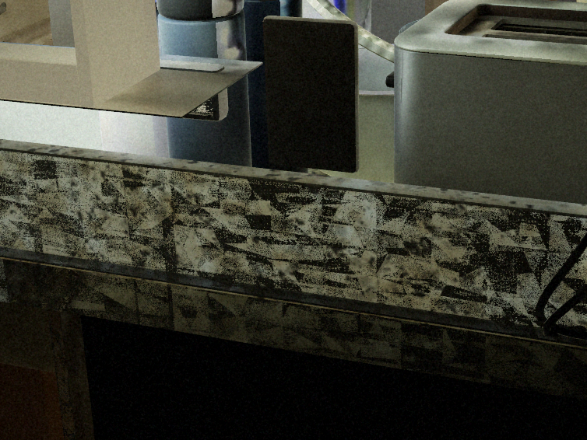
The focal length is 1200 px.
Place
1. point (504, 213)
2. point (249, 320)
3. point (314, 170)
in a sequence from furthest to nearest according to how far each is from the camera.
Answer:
point (314, 170) > point (249, 320) > point (504, 213)

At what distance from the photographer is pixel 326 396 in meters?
1.003

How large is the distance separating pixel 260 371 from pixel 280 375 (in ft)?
0.061

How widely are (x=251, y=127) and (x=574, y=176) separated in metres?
0.325

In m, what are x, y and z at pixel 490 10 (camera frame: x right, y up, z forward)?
(0.171, 0.182, 1.048)

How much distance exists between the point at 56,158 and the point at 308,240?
239mm

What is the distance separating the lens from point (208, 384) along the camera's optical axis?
104.6cm

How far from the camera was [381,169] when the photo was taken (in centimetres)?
117.3

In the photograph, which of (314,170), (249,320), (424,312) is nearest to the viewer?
(424,312)

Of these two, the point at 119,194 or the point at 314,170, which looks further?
the point at 314,170

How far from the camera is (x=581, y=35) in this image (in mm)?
1017

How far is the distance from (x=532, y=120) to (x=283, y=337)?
10.60 inches

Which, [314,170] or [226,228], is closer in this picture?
[226,228]

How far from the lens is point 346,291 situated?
933 mm

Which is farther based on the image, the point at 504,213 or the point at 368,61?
the point at 368,61

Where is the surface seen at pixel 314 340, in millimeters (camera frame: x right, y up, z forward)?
(17, -97, 962)

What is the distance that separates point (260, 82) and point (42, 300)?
0.278 meters

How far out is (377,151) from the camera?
1165mm

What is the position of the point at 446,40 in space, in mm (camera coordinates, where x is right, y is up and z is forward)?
(119, 139, 935)

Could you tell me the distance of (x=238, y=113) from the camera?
1024 mm

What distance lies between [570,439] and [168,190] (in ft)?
1.235

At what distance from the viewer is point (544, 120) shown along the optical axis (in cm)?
91.1

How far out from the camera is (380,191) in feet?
2.919
